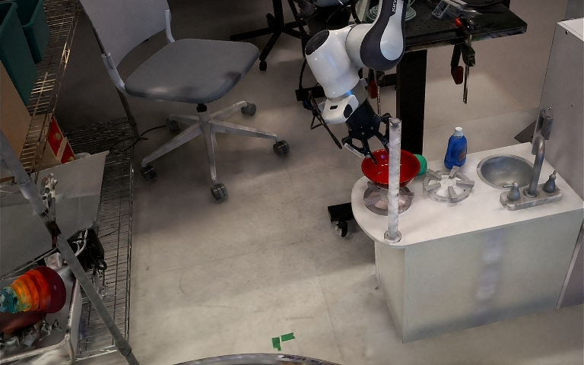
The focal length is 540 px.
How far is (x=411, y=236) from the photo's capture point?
1378 millimetres

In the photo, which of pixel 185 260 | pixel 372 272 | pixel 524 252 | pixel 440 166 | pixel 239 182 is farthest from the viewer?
pixel 239 182

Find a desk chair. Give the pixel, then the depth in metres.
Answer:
(196,75), 2.132 metres

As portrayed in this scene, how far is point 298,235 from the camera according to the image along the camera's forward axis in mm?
2041

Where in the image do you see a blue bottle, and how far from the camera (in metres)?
(456, 157), 1.526 metres

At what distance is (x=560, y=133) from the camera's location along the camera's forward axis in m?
1.448

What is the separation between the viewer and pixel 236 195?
7.438ft

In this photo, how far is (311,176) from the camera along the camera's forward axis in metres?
2.301

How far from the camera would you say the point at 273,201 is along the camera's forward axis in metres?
2.209

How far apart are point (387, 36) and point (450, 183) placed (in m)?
0.529

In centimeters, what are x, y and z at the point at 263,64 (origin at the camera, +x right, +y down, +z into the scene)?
(-16.0, -66.4, 303.6)

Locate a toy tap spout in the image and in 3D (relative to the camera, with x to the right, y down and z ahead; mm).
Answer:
[537,145], at (615, -92, 1351)

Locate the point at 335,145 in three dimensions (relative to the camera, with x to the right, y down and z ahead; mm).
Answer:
(198, -167, 2452)

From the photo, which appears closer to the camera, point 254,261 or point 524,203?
point 524,203

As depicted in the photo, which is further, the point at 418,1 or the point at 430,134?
the point at 430,134

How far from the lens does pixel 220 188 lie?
2.224 meters

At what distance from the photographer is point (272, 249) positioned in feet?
6.570

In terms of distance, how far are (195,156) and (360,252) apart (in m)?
0.982

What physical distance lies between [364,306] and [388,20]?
0.965 m

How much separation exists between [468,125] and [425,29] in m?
0.997
